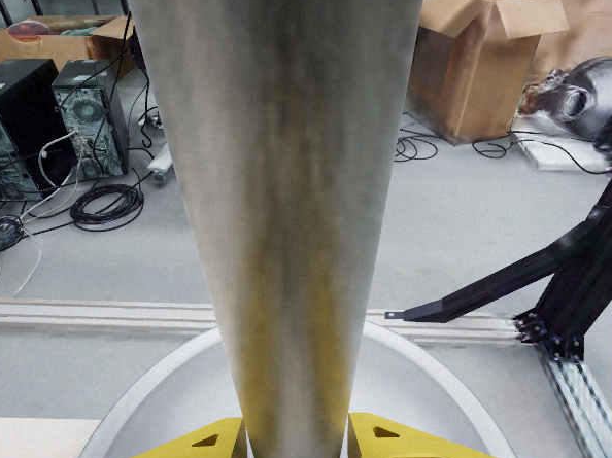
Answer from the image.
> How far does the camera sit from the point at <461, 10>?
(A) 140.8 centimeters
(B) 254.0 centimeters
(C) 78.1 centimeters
A
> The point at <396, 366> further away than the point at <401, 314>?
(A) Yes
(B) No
B
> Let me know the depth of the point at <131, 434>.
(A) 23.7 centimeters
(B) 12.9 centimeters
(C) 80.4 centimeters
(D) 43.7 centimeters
B
